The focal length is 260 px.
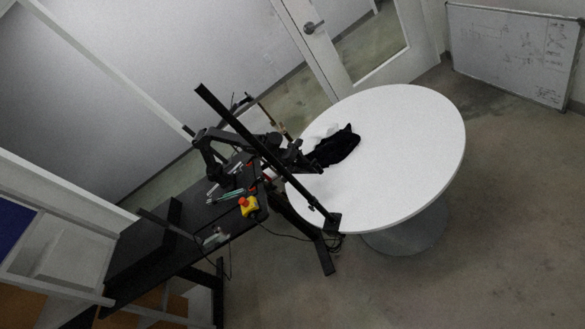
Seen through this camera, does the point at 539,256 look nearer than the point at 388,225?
No

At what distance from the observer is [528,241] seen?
50.48 inches

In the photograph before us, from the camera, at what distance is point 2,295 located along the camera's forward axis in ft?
4.998

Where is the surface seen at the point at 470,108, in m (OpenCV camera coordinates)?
(1.318, -0.415, 1.908)

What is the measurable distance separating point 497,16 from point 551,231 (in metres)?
1.267

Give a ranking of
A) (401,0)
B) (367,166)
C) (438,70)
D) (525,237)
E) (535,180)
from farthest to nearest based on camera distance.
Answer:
(438,70), (401,0), (535,180), (525,237), (367,166)

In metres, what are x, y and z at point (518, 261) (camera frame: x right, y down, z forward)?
(1.102, 0.474, 1.256)

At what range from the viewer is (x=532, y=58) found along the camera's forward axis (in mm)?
1515

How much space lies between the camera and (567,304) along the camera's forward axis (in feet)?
3.578

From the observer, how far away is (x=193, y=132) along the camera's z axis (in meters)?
1.452

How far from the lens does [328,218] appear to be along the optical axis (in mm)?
1086

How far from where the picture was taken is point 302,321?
164.8cm

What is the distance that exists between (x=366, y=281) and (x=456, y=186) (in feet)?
2.696

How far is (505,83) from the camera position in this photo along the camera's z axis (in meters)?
1.805

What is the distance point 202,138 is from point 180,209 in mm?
758

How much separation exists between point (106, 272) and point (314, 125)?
150.1 cm

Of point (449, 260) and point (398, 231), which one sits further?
point (398, 231)

